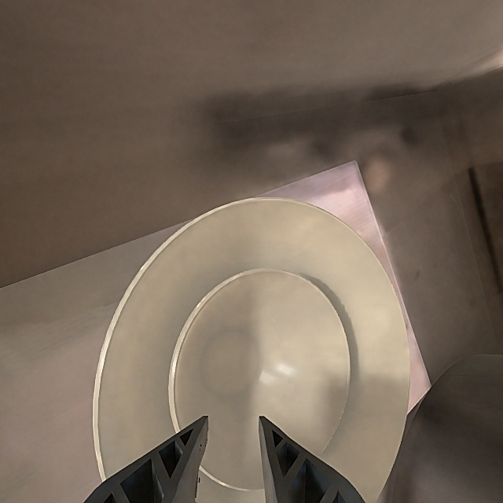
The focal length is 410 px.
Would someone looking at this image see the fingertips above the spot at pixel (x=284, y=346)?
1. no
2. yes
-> 1.
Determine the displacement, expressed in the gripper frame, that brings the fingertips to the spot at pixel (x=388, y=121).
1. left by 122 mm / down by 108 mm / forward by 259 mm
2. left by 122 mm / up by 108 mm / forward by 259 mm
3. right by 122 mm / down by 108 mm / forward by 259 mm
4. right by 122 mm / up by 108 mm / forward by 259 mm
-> 4.
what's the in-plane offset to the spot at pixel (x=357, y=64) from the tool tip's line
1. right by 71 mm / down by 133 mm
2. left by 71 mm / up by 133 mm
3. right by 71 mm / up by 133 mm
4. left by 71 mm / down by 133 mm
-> 3.
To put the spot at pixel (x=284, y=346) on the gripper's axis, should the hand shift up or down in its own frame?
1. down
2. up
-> 1.
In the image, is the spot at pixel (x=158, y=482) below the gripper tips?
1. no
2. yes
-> 2.
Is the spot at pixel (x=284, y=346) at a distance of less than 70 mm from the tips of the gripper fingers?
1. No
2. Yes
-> 1.
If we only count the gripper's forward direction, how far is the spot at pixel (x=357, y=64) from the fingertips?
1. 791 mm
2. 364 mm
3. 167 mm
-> 3.
